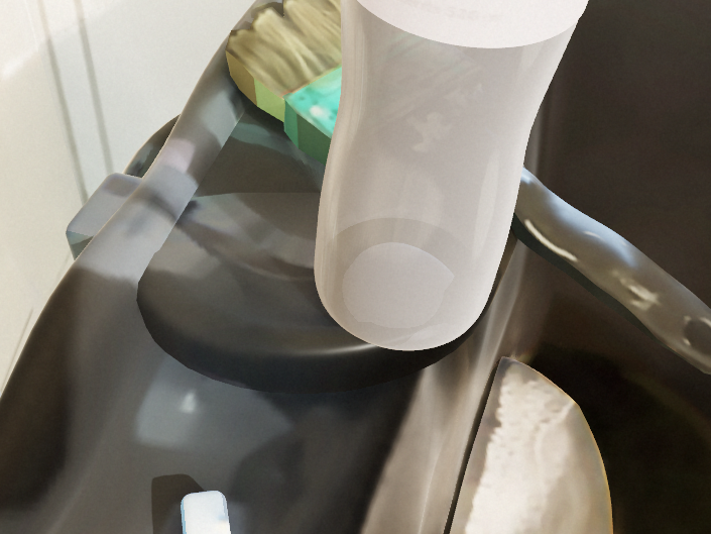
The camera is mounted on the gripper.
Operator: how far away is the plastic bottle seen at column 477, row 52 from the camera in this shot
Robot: about 189 millimeters
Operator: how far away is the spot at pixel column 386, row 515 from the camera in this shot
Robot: about 311 millimeters
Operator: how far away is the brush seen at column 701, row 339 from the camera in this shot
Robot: about 279 millimeters
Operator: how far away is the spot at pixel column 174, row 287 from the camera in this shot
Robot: about 280 millimeters
